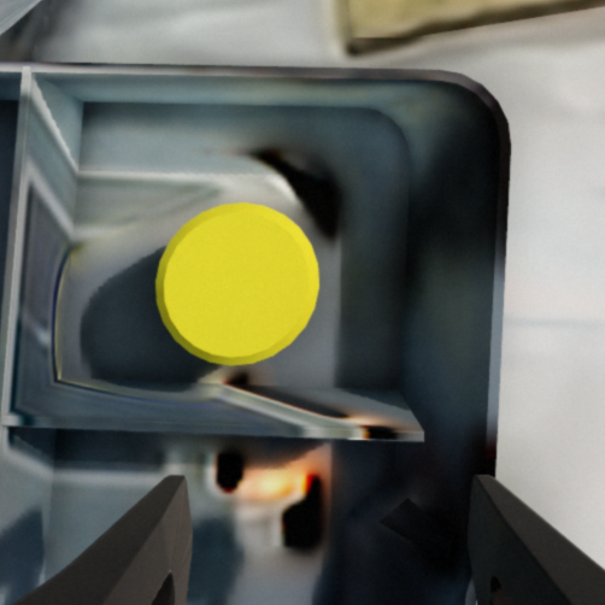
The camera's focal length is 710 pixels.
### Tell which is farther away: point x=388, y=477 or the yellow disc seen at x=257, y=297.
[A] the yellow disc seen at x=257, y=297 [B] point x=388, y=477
[B]

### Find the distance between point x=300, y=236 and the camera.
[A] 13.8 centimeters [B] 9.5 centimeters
[A]

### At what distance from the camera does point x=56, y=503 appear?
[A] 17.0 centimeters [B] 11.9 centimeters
[A]

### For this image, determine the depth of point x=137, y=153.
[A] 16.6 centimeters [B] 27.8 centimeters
[A]

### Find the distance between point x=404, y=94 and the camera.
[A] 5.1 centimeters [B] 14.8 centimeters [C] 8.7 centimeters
[B]

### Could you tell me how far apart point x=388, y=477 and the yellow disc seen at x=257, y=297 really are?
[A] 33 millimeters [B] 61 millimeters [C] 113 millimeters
[B]

